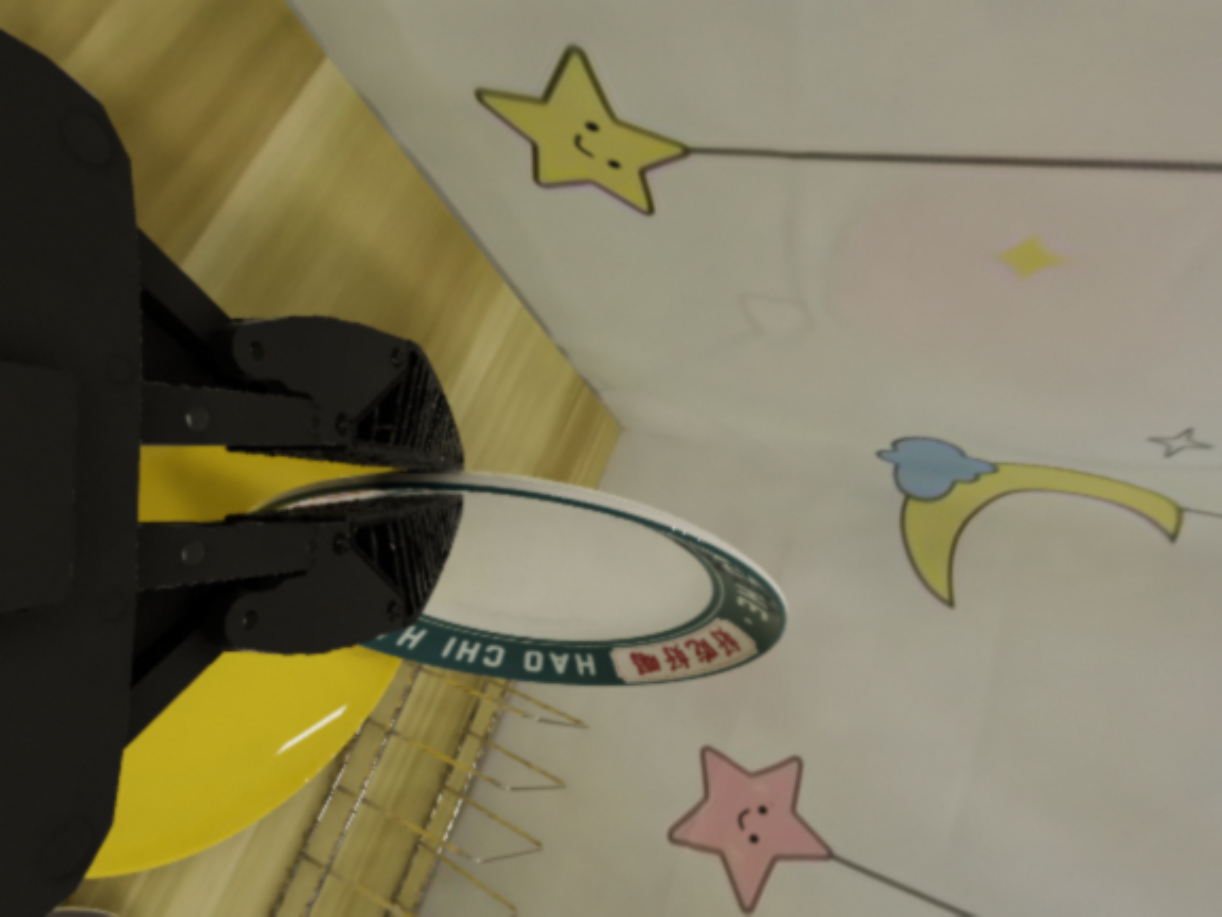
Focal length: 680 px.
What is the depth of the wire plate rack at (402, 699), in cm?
37.7
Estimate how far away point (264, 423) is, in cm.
10.7
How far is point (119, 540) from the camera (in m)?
0.068
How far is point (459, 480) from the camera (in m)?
0.173
